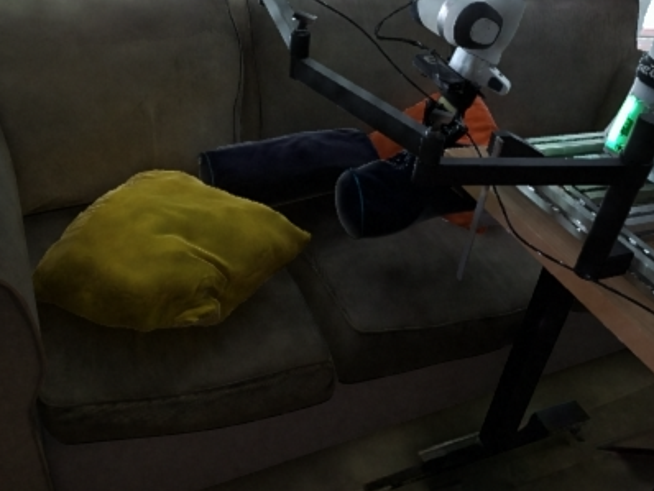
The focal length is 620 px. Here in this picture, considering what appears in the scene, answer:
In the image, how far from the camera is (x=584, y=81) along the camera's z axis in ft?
6.28

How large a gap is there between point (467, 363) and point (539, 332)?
0.28 m

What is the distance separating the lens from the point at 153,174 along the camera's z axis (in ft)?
4.31

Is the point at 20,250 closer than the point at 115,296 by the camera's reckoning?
Yes

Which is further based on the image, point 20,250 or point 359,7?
point 359,7

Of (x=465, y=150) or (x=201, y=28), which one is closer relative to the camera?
(x=465, y=150)

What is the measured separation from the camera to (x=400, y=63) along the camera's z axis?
5.455 ft

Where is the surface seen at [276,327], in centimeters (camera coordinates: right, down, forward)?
(-10.2, 16.9, 128.1)

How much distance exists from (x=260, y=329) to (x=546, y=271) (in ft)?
1.94

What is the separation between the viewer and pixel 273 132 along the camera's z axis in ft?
5.20

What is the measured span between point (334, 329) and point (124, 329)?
415 millimetres

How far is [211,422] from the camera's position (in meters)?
1.18

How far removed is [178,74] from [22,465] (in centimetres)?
86.6

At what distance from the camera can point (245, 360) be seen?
1210mm

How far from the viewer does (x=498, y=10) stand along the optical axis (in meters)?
1.15

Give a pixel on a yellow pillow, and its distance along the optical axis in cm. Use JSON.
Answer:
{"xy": [137, 275], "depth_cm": 108.9}

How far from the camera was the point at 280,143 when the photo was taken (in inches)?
56.93

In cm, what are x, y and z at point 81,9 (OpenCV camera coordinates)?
(-52.1, -50.3, 136.6)
